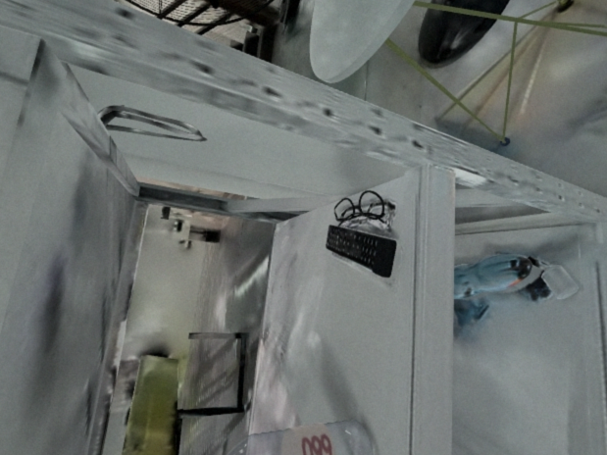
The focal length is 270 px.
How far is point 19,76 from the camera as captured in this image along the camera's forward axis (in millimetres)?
183

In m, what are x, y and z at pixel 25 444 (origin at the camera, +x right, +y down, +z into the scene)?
(-0.319, 0.250, 0.320)

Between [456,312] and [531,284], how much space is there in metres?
0.197

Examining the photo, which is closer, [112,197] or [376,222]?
[376,222]

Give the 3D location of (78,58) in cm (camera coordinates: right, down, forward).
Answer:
(-17.2, -13.0, 21.2)

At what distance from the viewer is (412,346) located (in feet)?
1.003

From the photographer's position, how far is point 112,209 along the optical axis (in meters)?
0.512

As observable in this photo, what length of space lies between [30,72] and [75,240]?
0.821 ft

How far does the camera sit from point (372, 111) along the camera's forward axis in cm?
30.0

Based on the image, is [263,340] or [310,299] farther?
[263,340]

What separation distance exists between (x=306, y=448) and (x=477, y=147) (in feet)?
1.400

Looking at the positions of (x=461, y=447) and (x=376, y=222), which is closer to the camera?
(x=376, y=222)

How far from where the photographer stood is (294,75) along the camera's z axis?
10.45 inches

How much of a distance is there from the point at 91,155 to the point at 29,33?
0.699 feet

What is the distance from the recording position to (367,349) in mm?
379

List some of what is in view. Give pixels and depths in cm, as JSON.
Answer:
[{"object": "black rectangular box", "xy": [352, 243], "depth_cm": 41.5}, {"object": "black framed eyeglasses", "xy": [339, 220], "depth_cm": 46.8}]

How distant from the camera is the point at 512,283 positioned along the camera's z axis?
1.854 feet

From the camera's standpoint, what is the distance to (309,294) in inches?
22.56
